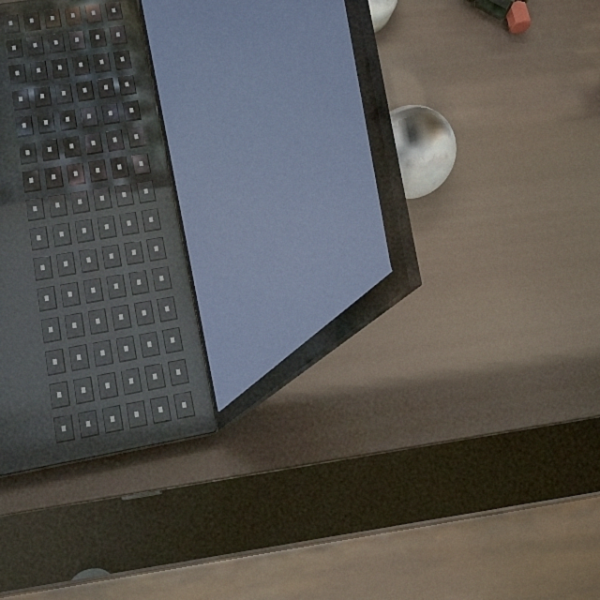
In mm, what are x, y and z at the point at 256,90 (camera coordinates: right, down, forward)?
(-24, -114, 383)

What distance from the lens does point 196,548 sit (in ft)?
3.678

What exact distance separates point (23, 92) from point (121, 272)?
0.158 metres

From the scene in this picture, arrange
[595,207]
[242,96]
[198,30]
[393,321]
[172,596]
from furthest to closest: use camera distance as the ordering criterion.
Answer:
[595,207] > [393,321] > [198,30] > [242,96] > [172,596]

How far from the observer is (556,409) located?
0.487 meters

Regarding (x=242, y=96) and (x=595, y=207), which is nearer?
(x=242, y=96)

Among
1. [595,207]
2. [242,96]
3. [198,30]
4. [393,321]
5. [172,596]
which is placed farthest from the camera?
[595,207]

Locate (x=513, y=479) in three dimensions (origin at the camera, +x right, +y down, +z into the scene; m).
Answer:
(0.362, 0.304, 1.187)

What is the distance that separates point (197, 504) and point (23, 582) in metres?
0.288

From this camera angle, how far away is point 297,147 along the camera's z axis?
1.133 ft

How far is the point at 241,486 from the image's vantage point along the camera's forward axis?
1153 mm

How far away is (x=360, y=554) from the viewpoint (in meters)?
0.288

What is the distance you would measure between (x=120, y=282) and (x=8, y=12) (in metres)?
0.235

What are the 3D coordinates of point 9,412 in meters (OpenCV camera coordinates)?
(-0.185, 0.072, 0.445)

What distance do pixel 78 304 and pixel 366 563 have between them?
273 mm

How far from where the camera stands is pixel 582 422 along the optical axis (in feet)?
4.014

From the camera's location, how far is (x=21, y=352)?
0.457 metres

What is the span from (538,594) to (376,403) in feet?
0.668

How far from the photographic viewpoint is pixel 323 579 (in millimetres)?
284

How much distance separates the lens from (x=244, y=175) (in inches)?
15.55

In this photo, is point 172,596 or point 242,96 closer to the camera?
point 172,596

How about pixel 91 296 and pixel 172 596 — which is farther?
pixel 91 296

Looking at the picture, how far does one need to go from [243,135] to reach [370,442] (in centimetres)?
21.9
